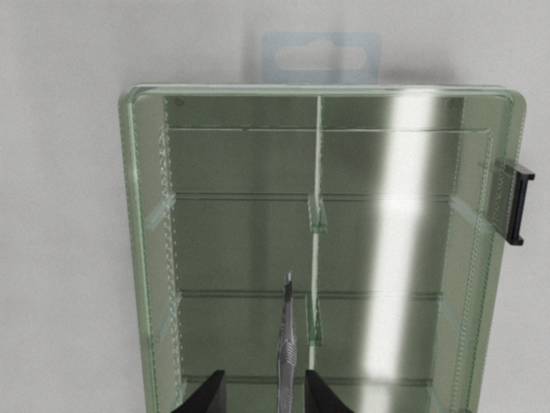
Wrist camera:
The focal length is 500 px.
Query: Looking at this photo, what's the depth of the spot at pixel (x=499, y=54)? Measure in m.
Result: 0.201
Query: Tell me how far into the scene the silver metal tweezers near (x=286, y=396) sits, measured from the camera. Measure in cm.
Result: 19.1
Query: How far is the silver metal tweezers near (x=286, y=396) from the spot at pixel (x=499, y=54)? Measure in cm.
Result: 15.9
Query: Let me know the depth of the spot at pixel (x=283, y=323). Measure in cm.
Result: 17.7
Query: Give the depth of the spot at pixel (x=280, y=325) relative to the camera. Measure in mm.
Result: 186
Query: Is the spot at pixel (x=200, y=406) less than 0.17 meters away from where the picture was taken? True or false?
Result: true
